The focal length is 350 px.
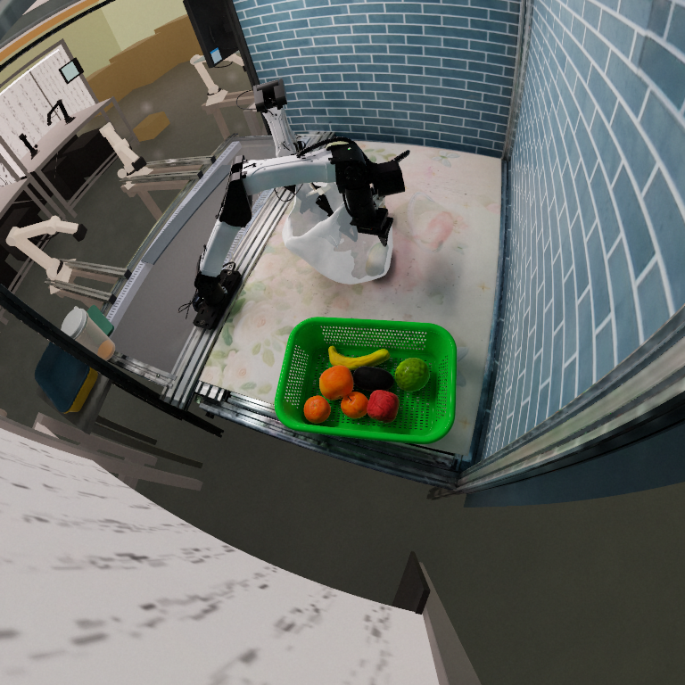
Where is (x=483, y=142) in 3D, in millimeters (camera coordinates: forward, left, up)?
(1154, -553, 783)

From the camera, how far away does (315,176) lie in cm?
64.0

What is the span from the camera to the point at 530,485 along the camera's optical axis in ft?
1.180

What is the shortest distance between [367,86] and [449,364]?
1093 millimetres

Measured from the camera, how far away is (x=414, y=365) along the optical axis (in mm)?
742

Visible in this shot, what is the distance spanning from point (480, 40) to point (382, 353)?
3.508ft

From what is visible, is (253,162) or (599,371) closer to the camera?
(599,371)

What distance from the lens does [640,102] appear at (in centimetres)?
17.3

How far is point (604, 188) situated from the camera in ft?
0.903

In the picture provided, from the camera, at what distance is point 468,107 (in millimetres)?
1042

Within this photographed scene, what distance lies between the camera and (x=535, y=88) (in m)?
0.659

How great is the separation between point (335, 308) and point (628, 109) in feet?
2.598

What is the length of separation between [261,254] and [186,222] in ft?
1.370

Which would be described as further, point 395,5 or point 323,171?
point 395,5

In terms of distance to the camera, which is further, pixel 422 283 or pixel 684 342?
pixel 422 283

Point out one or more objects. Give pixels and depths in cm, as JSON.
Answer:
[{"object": "light green custard apple", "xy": [408, 369], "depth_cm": 74.2}, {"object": "large orange", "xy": [342, 383], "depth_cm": 75.3}, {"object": "red apple", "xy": [387, 405], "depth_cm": 72.3}, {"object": "dark avocado", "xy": [375, 378], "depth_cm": 76.6}]

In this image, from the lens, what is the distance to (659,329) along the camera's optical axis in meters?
0.128

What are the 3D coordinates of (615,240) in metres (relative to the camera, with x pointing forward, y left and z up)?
(0.249, -0.253, 0.094)
